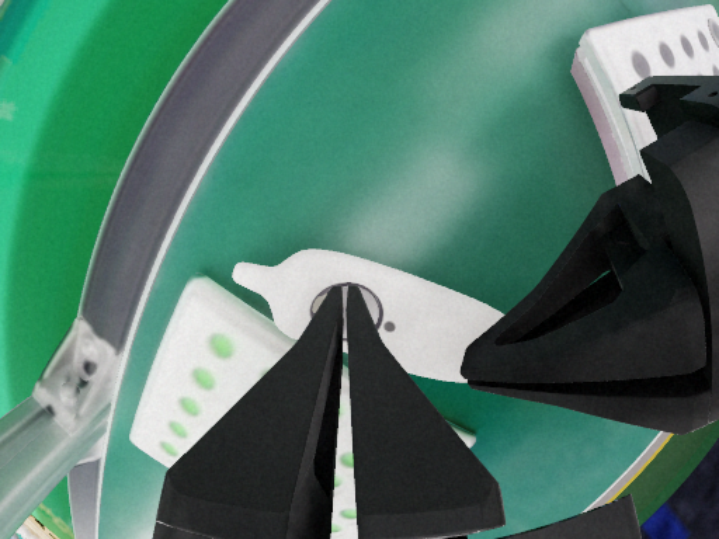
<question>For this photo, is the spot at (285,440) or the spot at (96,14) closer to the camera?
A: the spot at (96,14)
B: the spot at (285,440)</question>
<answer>B</answer>
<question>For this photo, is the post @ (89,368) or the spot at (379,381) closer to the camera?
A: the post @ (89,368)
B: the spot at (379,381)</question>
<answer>B</answer>
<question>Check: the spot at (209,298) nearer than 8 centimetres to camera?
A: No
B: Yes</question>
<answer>A</answer>
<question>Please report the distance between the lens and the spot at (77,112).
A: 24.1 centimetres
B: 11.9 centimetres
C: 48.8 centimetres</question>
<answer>B</answer>
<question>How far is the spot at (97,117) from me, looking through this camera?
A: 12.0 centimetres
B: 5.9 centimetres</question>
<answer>A</answer>
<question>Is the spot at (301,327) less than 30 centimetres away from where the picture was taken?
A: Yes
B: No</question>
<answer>A</answer>
